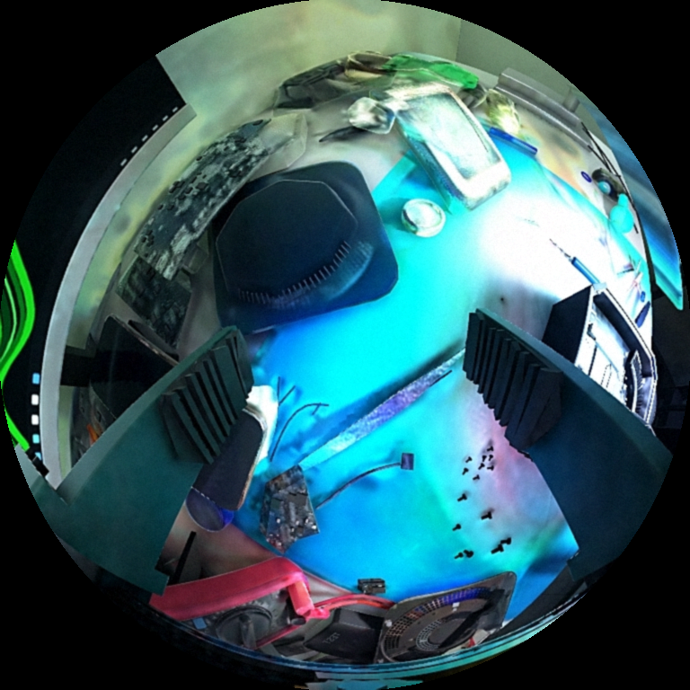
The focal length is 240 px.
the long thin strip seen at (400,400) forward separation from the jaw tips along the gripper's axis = 3.2 centimetres
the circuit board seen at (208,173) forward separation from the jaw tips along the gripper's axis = 13.9 centimetres
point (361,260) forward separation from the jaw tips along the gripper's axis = 8.3 centimetres
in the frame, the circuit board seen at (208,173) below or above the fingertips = above
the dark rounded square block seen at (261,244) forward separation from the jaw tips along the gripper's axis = 7.9 centimetres
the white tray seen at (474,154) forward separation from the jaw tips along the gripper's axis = 13.8 centimetres
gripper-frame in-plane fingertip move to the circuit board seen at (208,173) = 13.9 centimetres left; 11.7 centimetres up
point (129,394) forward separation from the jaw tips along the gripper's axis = 1.6 centimetres
